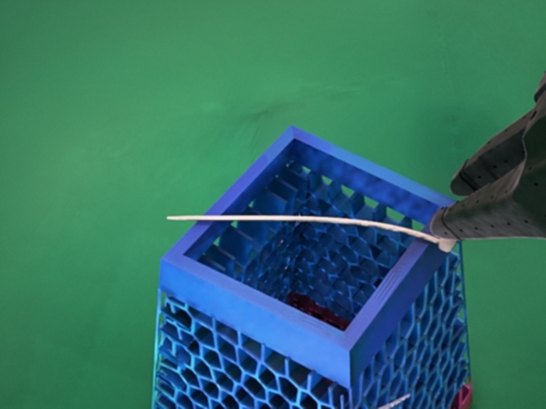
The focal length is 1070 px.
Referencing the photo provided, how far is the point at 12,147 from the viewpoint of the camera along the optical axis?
763 mm

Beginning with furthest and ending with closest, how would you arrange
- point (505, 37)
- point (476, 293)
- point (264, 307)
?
point (505, 37), point (476, 293), point (264, 307)

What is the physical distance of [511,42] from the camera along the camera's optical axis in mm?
845

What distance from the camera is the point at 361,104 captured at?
31.16 inches

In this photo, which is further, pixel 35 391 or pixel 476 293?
pixel 476 293

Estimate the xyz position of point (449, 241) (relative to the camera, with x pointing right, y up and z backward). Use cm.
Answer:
(7.2, -1.5, -43.8)

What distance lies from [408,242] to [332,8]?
16.83 inches

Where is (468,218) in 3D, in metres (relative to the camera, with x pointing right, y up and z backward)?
(0.072, -0.005, -0.394)

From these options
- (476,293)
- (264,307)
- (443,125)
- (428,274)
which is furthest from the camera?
(443,125)

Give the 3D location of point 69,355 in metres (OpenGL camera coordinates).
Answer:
(-0.119, -0.088, -0.625)

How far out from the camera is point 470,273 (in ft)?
2.187

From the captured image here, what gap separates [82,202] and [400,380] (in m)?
0.316

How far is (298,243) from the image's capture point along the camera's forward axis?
56.5 cm

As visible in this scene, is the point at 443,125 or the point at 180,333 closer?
the point at 180,333

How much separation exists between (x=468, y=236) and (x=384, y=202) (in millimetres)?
91

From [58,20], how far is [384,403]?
0.526m

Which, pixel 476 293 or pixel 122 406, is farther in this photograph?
pixel 476 293

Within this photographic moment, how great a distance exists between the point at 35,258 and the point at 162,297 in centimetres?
9.0

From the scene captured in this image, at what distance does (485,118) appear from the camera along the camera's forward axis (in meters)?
0.777

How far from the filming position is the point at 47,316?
647 mm

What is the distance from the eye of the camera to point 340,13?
88.0cm

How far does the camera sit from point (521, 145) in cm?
40.9

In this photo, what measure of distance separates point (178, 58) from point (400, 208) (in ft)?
1.286
